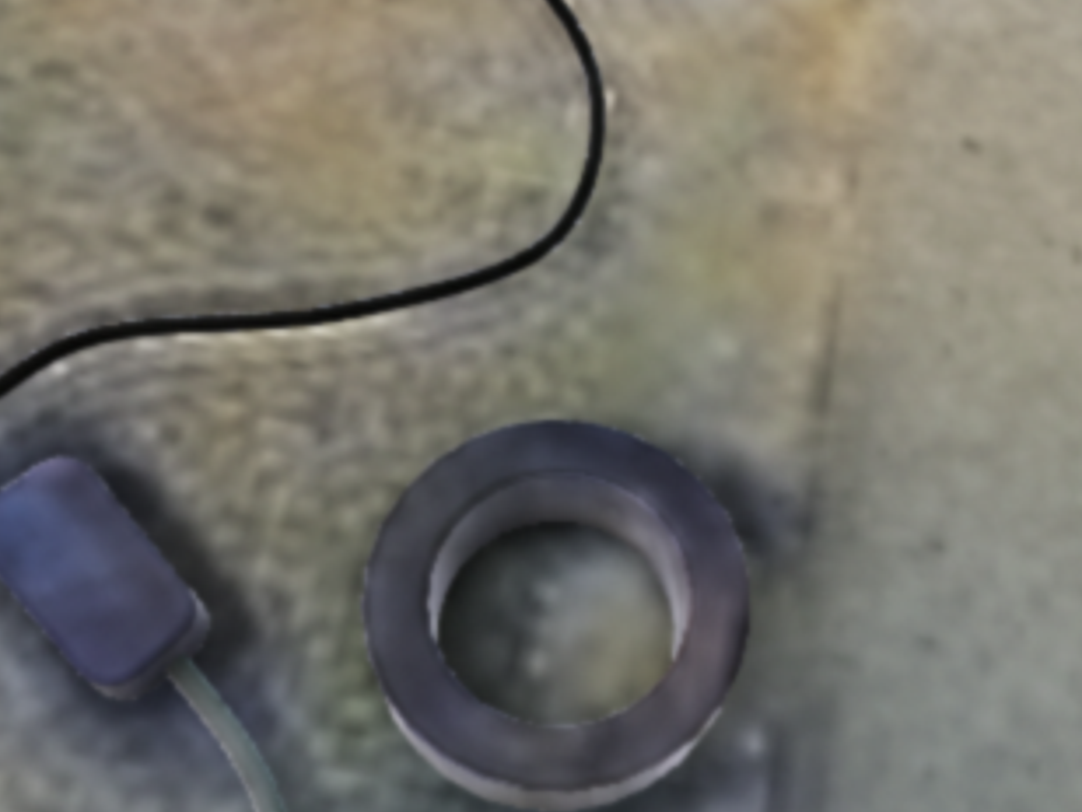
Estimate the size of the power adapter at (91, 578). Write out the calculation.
Actual span ≈ 7.6 cm
Opposite edges: (13, 483), (164, 667)
Span in the image = √((164 - 13)² + (667 - 483)²) = 238 px
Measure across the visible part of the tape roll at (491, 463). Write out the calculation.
Actual span ≈ 11.8 cm
Opposite edges: (361, 616), (748, 616)
Span in the image = 748 - 361 = 387 px
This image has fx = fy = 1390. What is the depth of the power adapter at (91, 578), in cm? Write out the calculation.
Depth = focal length · actual span / span in the image = 1390 · 7.6 / 238 = 44.4 cm
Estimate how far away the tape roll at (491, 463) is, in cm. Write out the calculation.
Depth = focal length · actual span / span in the image = 1390 · 11.8 / 387 = 42.4 cm
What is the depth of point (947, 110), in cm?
56.5
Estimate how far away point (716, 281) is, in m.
0.52
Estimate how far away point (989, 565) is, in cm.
49.9
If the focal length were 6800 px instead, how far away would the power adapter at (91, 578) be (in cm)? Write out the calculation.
Depth = focal length · actual span / span in the image = 6800 · 7.6 / 238 = 217.1 cm
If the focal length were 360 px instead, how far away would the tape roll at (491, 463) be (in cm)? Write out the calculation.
Depth = focal length · actual span / span in the image = 360 · 11.8 / 387 = 11.0 cm
